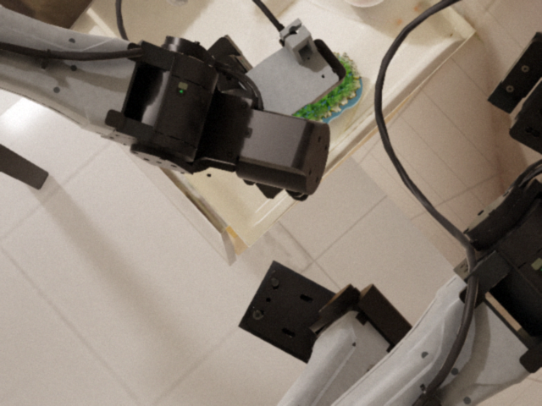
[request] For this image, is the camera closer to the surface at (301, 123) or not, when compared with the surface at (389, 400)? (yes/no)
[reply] No.
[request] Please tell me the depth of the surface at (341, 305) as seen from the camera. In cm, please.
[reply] 78.2 centimeters.
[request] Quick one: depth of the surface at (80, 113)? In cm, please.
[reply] 56.6 centimeters.
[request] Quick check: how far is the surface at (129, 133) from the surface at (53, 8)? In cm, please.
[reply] 42.8 centimeters.
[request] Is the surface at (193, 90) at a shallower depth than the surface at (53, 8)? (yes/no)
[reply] Yes.
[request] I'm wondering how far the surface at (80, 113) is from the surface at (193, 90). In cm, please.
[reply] 7.8 centimeters.
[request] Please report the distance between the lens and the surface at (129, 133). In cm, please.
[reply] 57.3 centimeters.
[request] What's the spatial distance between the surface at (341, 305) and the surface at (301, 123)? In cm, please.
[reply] 22.8 centimeters.
